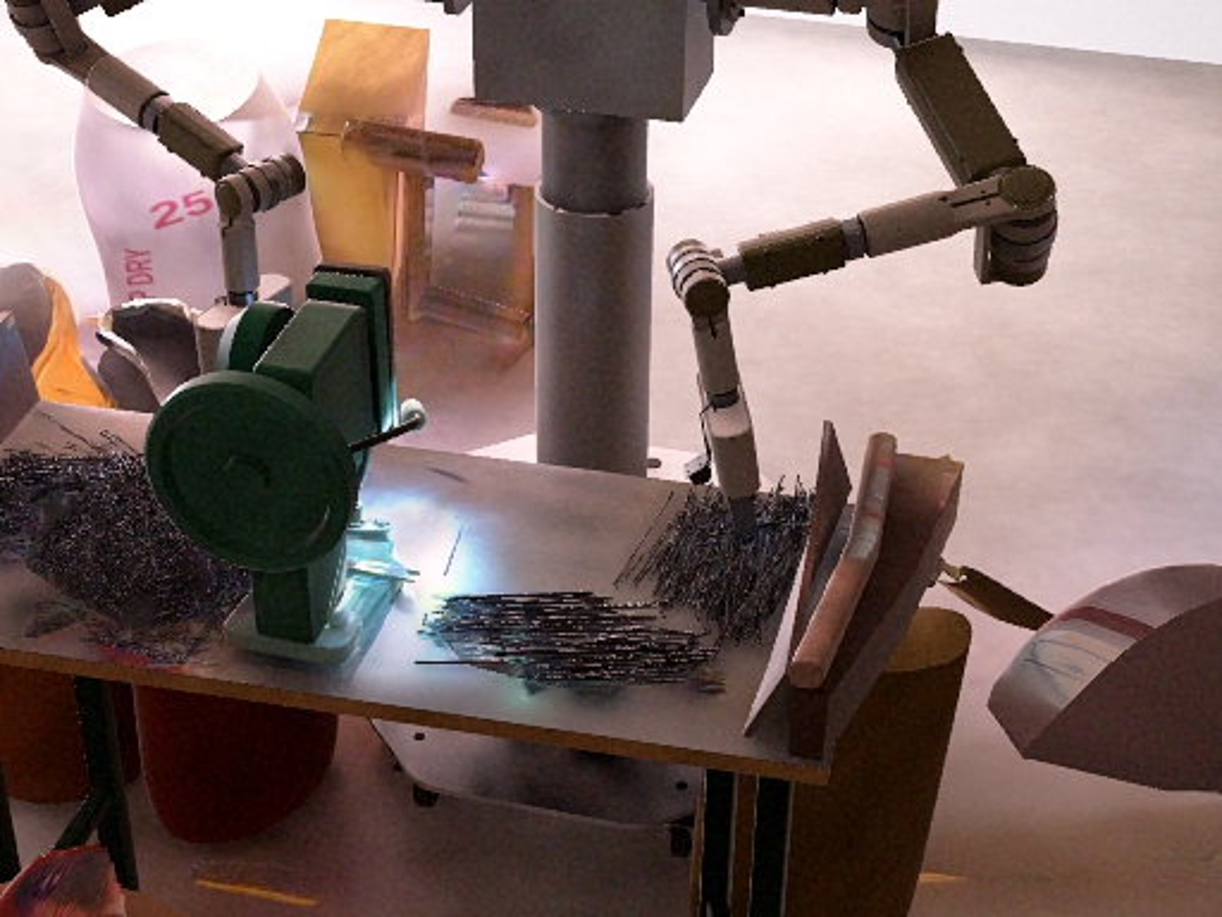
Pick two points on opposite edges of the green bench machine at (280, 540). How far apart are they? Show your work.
Actual span ≈ 38.3 cm
Opposite edges: (274, 668), (291, 309)
Span in the image = sqrt((291 - 274)^2 + (668 - 309)^2) = 359 px
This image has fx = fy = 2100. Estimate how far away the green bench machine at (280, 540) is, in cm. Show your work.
Depth = focal length * actual span / span in the image = 2100 * 38.3 / 359 = 224.0 cm
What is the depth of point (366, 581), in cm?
233.3
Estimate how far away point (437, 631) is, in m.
2.295
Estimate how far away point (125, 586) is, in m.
2.310
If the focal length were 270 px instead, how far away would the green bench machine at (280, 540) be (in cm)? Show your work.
Depth = focal length * actual span / span in the image = 270 * 38.3 / 359 = 28.8 cm
